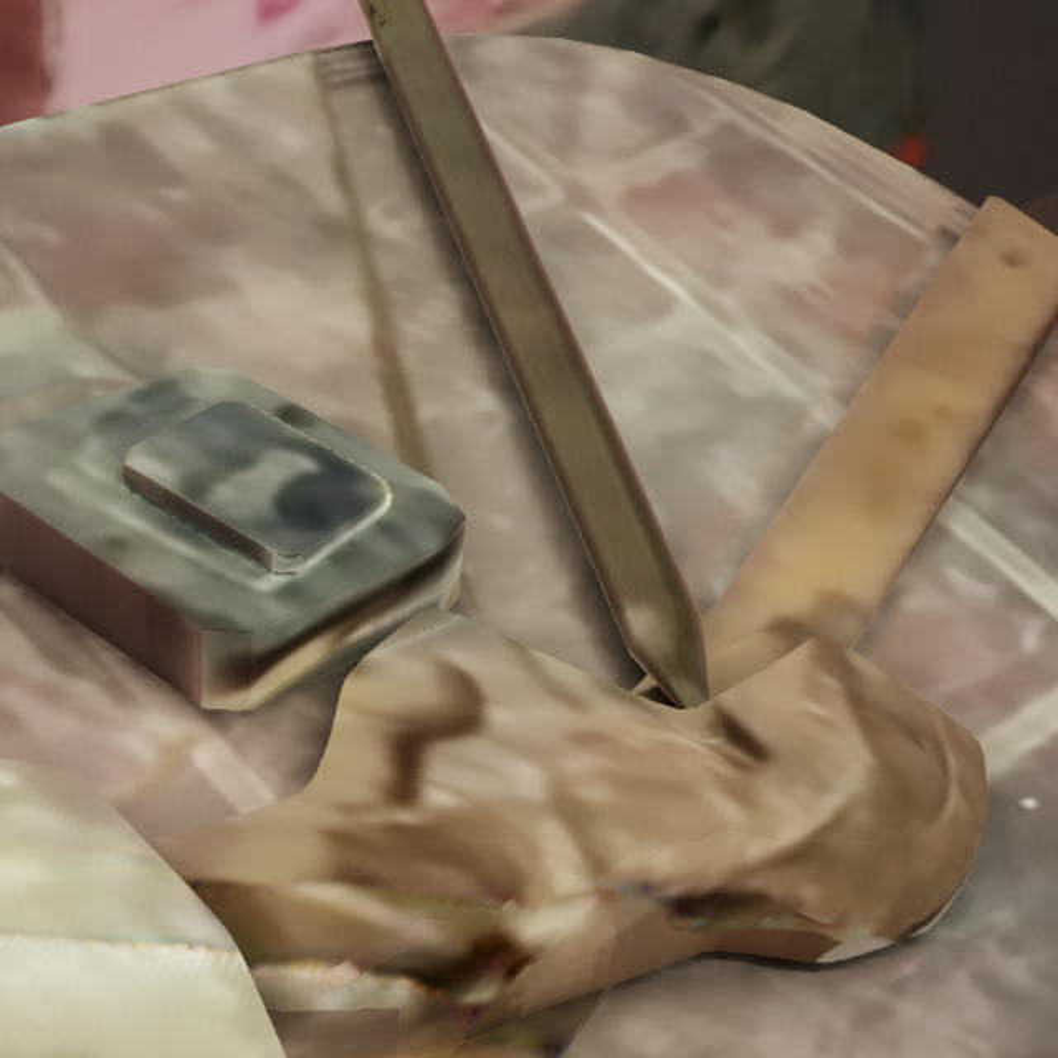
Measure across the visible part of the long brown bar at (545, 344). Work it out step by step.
Real size ≈ 1.4 cm
Endpoints: (507, 361), (575, 333)
Size in pixels = √((575 - 507)² + (361 - 333)²) = 74 px
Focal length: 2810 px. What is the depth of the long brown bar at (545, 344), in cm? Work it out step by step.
Distance from the camera = focal length × real size / size in pixels = 2810 × 1.4 / 74 = 53.2 cm
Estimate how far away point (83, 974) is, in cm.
39.4
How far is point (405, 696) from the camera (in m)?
0.463
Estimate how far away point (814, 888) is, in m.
0.434
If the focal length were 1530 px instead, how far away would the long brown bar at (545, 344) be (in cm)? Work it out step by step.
Distance from the camera = focal length × real size / size in pixels = 1530 × 1.4 / 74 = 28.9 cm
